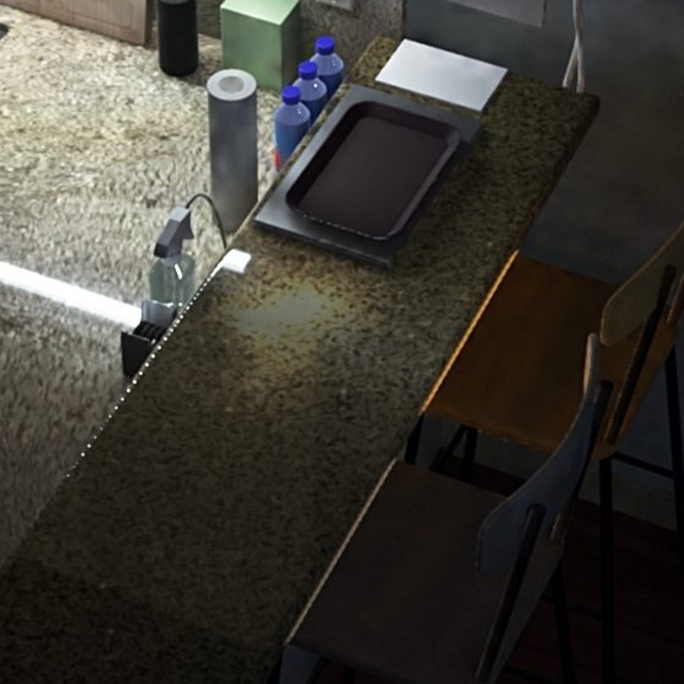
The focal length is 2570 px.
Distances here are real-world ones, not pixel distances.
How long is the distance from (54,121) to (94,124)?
68 millimetres

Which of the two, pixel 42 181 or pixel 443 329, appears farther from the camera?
pixel 42 181

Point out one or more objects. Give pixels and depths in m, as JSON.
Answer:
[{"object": "dark bottle", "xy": [181, 6], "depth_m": 4.332}, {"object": "box", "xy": [273, 54], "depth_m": 4.361}, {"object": "seat", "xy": [420, 602], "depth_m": 3.877}, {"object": "tray", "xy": [357, 165], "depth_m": 4.066}]

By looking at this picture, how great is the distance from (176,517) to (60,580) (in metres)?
0.190

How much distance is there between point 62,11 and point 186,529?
4.338ft

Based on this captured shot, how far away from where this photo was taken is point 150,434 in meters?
3.678

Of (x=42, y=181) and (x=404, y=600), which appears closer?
(x=404, y=600)

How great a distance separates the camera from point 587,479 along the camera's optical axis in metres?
4.867

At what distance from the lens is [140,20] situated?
446.5 centimetres

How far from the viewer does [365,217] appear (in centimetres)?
398.0

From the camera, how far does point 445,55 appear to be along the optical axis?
4.287m

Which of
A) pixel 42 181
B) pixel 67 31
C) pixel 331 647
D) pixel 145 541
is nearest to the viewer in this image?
pixel 145 541

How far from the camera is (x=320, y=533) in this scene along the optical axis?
354.8cm

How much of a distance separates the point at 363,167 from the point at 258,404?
52.3 cm

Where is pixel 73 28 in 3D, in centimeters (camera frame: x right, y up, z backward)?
(-47.6, 55.4, -453.9)

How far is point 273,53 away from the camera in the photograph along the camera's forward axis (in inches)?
171.61

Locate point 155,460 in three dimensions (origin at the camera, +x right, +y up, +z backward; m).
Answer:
(-0.265, -0.168, -3.642)

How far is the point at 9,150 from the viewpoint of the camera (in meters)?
4.302
